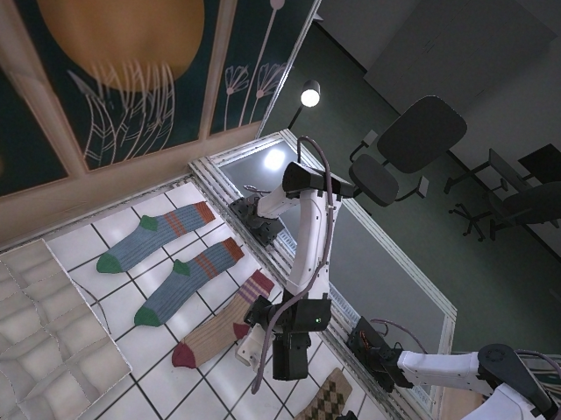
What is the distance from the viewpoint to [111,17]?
1.109ft

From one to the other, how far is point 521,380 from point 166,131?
36.05 inches

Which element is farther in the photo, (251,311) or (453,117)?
(453,117)

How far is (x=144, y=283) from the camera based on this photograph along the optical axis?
0.554 metres

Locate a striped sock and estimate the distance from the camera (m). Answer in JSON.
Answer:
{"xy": [218, 339], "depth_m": 0.553}

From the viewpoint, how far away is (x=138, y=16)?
1.180 feet

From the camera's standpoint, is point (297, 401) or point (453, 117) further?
point (453, 117)

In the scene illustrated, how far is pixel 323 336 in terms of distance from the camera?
0.707 metres

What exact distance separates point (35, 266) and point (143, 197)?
11.83 inches

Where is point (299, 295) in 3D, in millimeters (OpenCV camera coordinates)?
(30, 134, 334)

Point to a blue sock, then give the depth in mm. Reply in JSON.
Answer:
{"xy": [175, 296], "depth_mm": 564}

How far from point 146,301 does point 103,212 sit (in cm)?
32.1

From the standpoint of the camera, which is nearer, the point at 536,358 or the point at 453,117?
the point at 536,358

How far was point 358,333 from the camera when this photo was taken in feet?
2.371

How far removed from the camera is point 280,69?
2.397ft

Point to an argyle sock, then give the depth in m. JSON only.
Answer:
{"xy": [335, 399], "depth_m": 0.602}

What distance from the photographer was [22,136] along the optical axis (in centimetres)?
38.0

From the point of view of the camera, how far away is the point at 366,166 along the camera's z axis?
1905 millimetres

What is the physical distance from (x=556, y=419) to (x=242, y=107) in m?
0.974

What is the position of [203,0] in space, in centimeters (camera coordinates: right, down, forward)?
(-14.7, -40.2, 40.7)
